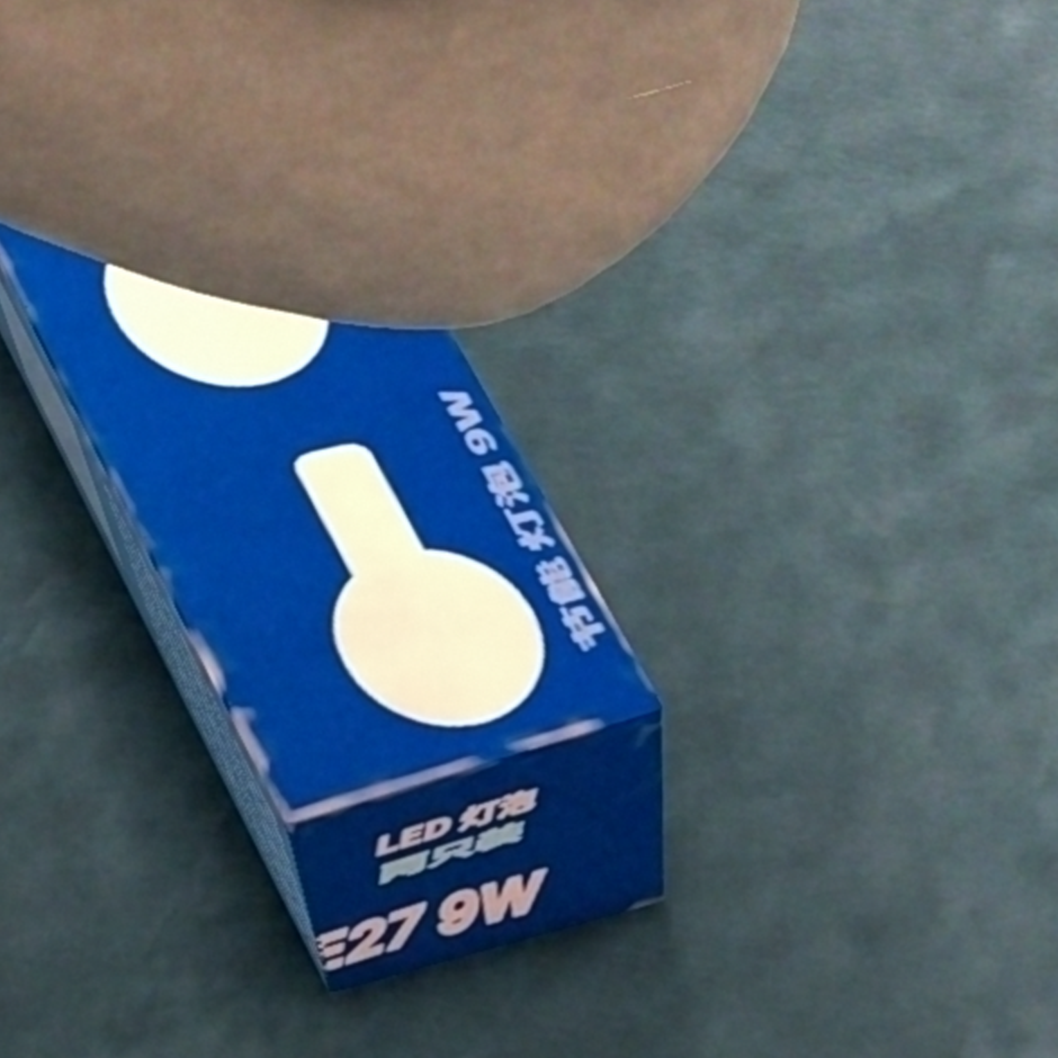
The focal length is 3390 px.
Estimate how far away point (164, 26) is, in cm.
32.0
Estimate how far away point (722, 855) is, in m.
0.494
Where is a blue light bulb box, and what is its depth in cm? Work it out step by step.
Position in the image: (360, 477)
Edges: (147, 628), (514, 445)
Size in pixels = √((514 - 147)² + (628 - 445)²) = 410 px
Real size ≈ 6.1 cm
Depth = focal length × real size / size in pixels = 3390 × 6.1 / 410 = 50.4 cm
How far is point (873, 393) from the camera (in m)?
0.584
